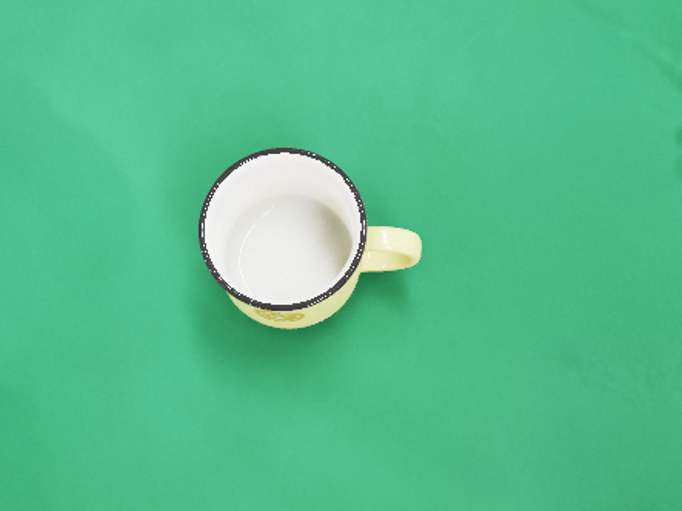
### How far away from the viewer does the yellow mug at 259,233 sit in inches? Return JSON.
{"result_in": 37.9}

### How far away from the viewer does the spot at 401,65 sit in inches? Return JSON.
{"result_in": 39.3}

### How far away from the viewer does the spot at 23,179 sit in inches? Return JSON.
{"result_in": 38.6}

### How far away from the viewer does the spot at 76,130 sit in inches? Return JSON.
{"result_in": 38.8}

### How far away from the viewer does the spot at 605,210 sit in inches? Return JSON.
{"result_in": 38.2}

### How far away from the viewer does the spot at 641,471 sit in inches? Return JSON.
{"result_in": 36.5}

